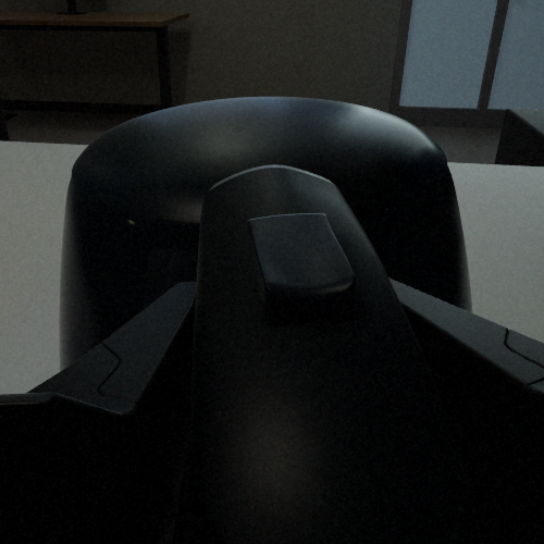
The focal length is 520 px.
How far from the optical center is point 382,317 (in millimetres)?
82

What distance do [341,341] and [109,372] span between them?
0.032 metres

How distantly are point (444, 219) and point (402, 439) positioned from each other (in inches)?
3.24

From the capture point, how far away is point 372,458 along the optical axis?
66 millimetres

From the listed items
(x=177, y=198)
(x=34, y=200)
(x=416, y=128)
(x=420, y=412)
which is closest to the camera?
(x=420, y=412)

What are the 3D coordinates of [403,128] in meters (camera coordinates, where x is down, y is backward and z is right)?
(-0.043, -0.154, 0.039)

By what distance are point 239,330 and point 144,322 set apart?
1.7cm

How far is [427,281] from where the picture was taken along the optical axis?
0.131 metres

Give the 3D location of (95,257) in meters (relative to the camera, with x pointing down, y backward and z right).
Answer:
(-0.004, -0.129, -0.044)

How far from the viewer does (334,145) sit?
13.5 cm

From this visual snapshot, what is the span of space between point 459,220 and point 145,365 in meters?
0.110

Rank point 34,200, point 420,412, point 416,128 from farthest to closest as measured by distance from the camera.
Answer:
point 34,200 > point 416,128 > point 420,412

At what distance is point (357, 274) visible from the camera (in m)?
0.088

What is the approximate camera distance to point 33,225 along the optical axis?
0.558 meters

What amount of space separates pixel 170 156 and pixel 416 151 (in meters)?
0.066

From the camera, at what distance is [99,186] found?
13.2 cm

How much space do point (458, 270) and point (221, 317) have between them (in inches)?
3.32

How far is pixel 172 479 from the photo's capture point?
82 millimetres

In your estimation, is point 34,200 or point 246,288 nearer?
point 246,288

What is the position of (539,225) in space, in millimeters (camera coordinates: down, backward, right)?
(-53, -588, 294)

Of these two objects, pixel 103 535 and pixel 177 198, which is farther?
pixel 177 198

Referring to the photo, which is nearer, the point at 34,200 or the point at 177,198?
the point at 177,198

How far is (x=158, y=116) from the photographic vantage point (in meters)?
0.162
